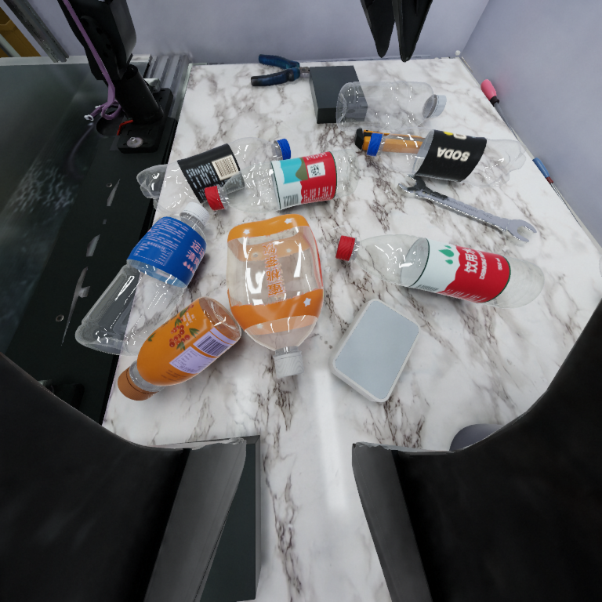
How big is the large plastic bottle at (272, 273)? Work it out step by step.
True size: about 16.7 cm
Edge pixels: (264, 220), (286, 358)
Size in pixels = sqrt((286 - 264)^2 + (358 - 220)^2) = 140 px
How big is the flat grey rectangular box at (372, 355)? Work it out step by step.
True size: about 10.8 cm
Edge pixels: (352, 387), (400, 312)
Size in pixels = sqrt((400 - 352)^2 + (387 - 312)^2) = 89 px
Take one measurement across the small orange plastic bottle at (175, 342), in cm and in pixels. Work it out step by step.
True size: about 6.1 cm
Edge pixels: (162, 325), (199, 372)
Size in pixels = sqrt((199 - 162)^2 + (372 - 325)^2) = 60 px
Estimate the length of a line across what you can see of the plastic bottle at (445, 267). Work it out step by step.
True size: about 6.0 cm
Edge pixels: (440, 293), (451, 244)
Size in pixels = sqrt((451 - 440)^2 + (293 - 244)^2) = 50 px
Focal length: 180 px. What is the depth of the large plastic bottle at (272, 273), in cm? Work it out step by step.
Distance from the camera = focal length * true size / size in pixels = 180 * 16.7 / 140 = 21.5 cm
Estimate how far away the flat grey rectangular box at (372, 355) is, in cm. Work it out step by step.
Distance from the camera = focal length * true size / size in pixels = 180 * 10.8 / 89 = 21.8 cm
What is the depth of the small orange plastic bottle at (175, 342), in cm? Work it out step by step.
Distance from the camera = focal length * true size / size in pixels = 180 * 6.1 / 60 = 18.3 cm
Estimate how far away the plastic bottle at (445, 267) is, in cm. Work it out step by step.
Distance from the camera = focal length * true size / size in pixels = 180 * 6.0 / 50 = 21.6 cm
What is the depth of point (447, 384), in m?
0.219
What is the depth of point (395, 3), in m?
0.229
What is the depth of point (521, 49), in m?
0.385
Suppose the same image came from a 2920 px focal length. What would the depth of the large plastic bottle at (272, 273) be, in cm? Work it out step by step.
Distance from the camera = focal length * true size / size in pixels = 2920 * 16.7 / 140 = 348.3 cm
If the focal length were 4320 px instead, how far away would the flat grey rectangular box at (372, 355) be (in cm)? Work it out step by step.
Distance from the camera = focal length * true size / size in pixels = 4320 * 10.8 / 89 = 524.2 cm
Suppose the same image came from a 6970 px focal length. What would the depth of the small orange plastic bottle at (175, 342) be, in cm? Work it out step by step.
Distance from the camera = focal length * true size / size in pixels = 6970 * 6.1 / 60 = 708.6 cm
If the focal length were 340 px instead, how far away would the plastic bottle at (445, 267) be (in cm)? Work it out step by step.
Distance from the camera = focal length * true size / size in pixels = 340 * 6.0 / 50 = 40.8 cm
